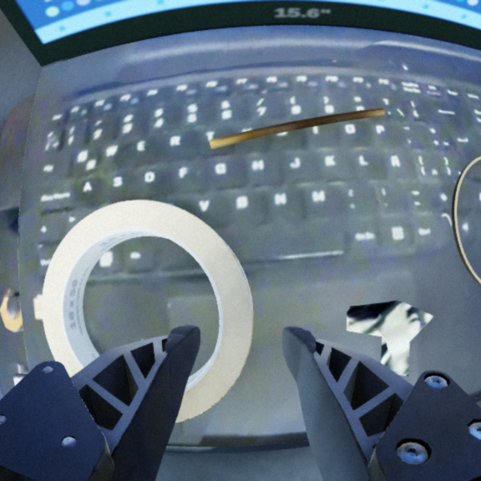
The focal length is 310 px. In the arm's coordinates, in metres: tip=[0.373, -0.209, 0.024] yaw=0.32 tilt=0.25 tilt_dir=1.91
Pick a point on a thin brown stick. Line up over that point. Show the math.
Thin brown stick: at (321, 119)
Where the gripper would land: (242, 340)
Gap right in the picture: about 0.039 m
Gap up in the picture: about 0.107 m
Picture right, in the arm's axes = (cos(yaw), sin(yaw)) = (cos(0.32), sin(0.32)) = (0.949, 0.315)
Picture up, in the arm's axes = (-sin(yaw), cos(yaw)) = (-0.315, 0.949)
Move = gap right * picture right + gap up * picture up = 0.039 * (0.949, 0.315) + 0.107 * (-0.315, 0.949) = (0.003, 0.114) m
Goal = tip + move = (0.373, -0.209) + (0.003, 0.114) = (0.376, -0.095) m
Length of the move = sqrt(0.003^2 + 0.114^2) = 0.114 m
Lined up before the move (within 0.02 m)? 0.114 >= 0.02, so no
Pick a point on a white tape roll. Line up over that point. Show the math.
White tape roll: at (118, 225)
Where the gripper would land: (242, 340)
Gap right in the picture: about -0.056 m
Gap up in the picture: about 0.047 m
Picture right, in the arm's axes = (cos(yaw), sin(yaw)) = (cos(0.32), sin(0.32)) = (0.949, 0.315)
Picture up, in the arm's axes = (-sin(yaw), cos(yaw)) = (-0.315, 0.949)
Move = gap right * picture right + gap up * picture up = -0.056 * (0.949, 0.315) + 0.047 * (-0.315, 0.949) = (-0.068, 0.027) m
Goal = tip + move = (0.373, -0.209) + (-0.068, 0.027) = (0.305, -0.182) m
Length of the move = sqrt((-0.068)^2 + 0.027^2) = 0.073 m
Lined up before the move (within 0.02 m)? 0.073 >= 0.02, so no
